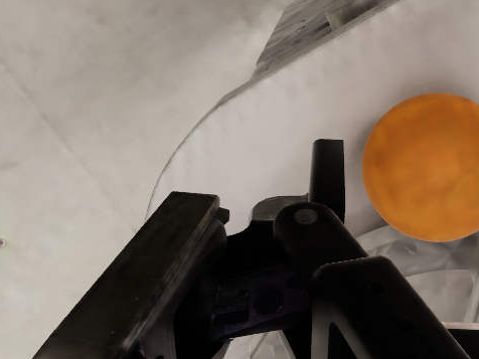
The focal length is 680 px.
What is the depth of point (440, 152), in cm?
17.0
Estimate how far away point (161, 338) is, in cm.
10.2
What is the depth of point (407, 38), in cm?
19.6
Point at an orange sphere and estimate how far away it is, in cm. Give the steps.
Position in the image: (433, 145)
Opposite edges: (404, 100), (470, 234)
Size in the image = sqrt((470 - 404)^2 + (234 - 100)^2) = 149 px
Physical size: about 4.0 cm
Distance = focal length * physical size / size in the image = 680 * 4.0 / 149 = 18.3 cm
